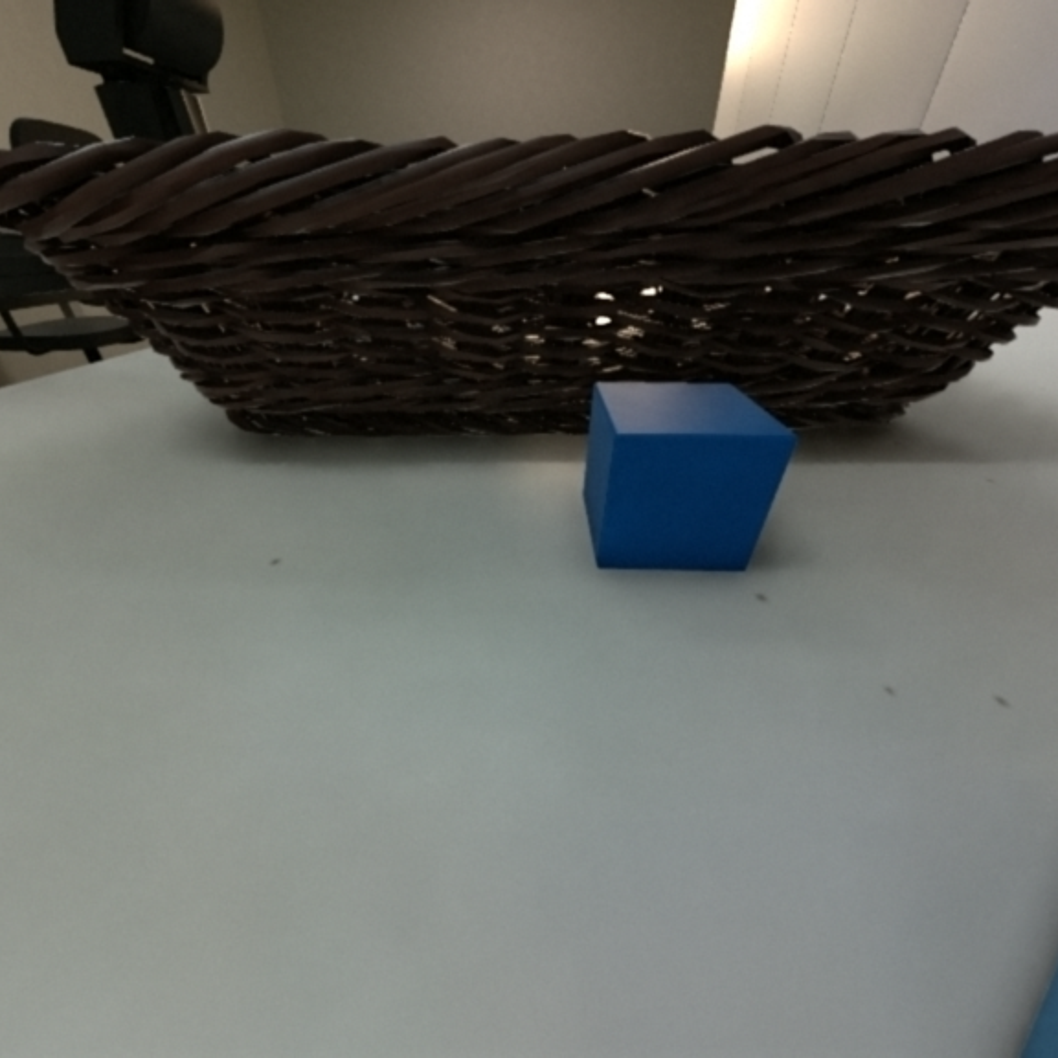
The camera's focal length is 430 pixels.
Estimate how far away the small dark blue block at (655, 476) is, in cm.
8.3
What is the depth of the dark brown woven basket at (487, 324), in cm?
10.6
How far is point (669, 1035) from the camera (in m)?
0.04
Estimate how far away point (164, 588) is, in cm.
8.3
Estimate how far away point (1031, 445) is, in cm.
13.4
